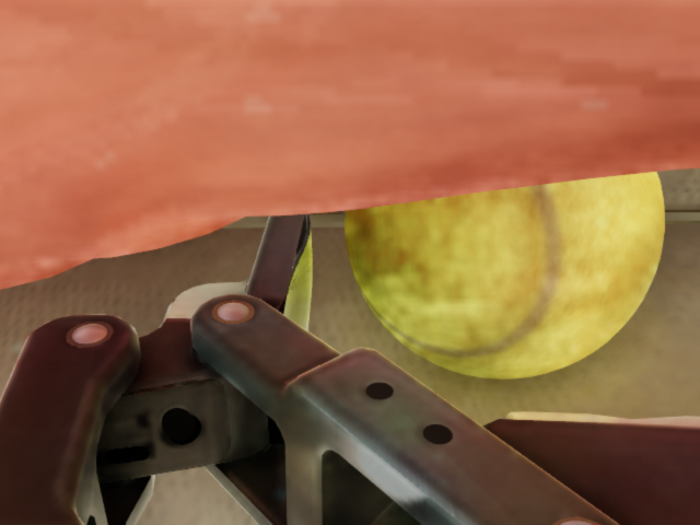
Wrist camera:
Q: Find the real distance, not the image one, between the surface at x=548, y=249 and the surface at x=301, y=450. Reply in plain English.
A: The distance from the surface at x=548, y=249 to the surface at x=301, y=450 is 6.5 cm.
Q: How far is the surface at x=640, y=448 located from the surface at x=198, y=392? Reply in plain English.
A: A string stretched from the surface at x=640, y=448 to the surface at x=198, y=392 would measure 5.6 cm.
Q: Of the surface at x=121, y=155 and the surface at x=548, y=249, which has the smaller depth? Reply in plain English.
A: Of the surface at x=548, y=249 and the surface at x=121, y=155, the one nearer the lens is the surface at x=121, y=155.
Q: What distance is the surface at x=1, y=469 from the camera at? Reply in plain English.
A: From the lens, the surface at x=1, y=469 is about 8.5 cm away.
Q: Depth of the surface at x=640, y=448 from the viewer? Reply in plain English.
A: The surface at x=640, y=448 appears at a camera distance of 9.3 cm.
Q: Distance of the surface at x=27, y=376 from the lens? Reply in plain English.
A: The surface at x=27, y=376 sits 9.9 cm from the camera.
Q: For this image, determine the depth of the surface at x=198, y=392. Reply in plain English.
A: The distance between the lens and the surface at x=198, y=392 is 11.0 cm.
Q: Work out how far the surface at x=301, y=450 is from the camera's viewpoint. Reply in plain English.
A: The surface at x=301, y=450 appears at a camera distance of 9.6 cm.
